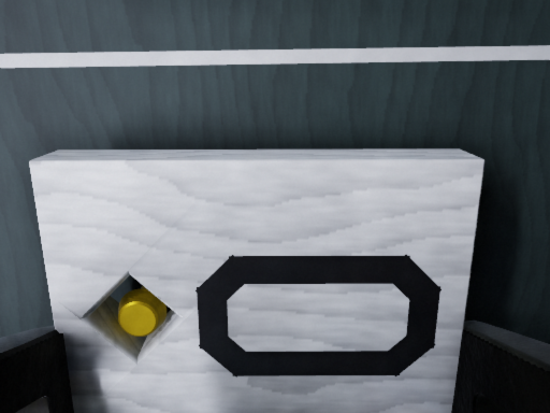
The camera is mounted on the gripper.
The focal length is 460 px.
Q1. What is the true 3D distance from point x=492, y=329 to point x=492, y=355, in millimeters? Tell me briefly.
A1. The segment joining point x=492, y=329 and point x=492, y=355 has a length of 9 mm.

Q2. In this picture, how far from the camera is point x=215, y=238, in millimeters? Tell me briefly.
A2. Point x=215, y=238 lies at roughly 71 mm from the camera.

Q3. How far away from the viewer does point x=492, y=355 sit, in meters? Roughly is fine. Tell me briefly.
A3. The distance from the camera to point x=492, y=355 is 0.07 m.

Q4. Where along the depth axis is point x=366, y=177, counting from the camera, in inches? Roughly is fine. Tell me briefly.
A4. From the viewpoint of this photo, point x=366, y=177 is 3 in away.

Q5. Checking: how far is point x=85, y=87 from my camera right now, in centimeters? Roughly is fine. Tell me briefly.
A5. Measured from the camera, point x=85, y=87 is 8 cm away.

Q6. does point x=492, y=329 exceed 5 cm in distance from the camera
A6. yep

